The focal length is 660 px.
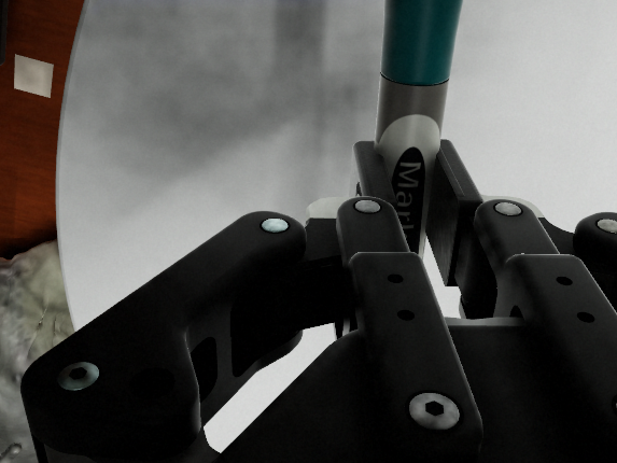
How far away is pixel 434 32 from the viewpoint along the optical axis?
0.457 ft

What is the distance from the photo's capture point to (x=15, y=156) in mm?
1033

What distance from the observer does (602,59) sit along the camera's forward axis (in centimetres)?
23.4

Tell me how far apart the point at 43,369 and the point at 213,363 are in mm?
31

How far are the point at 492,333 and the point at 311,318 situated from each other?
1.54 inches

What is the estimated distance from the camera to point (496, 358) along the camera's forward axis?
96mm

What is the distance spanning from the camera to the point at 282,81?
0.767 ft

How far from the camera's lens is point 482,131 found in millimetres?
247

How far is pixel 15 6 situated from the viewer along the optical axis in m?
0.914

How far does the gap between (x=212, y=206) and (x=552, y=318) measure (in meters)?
0.182

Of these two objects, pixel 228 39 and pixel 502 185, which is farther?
pixel 502 185

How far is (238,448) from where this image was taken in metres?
0.081

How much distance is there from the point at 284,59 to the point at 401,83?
0.092 meters

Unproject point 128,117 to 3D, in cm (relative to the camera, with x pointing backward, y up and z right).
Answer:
(-23.9, 4.1, -6.6)

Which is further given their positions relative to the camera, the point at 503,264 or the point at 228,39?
the point at 228,39

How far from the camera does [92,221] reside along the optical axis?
0.261 metres

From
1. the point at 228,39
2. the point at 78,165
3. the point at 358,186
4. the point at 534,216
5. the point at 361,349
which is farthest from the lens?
the point at 78,165

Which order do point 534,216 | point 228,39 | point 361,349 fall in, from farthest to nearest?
point 228,39, point 534,216, point 361,349

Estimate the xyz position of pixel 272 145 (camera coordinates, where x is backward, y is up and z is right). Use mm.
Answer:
(-247, 32, -13)

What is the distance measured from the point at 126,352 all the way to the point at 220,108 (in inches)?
6.26

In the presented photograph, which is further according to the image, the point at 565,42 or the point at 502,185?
the point at 502,185

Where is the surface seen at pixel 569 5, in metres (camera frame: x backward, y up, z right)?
(-0.224, 0.077, 0.089)

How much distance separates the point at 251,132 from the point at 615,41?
13.4 cm
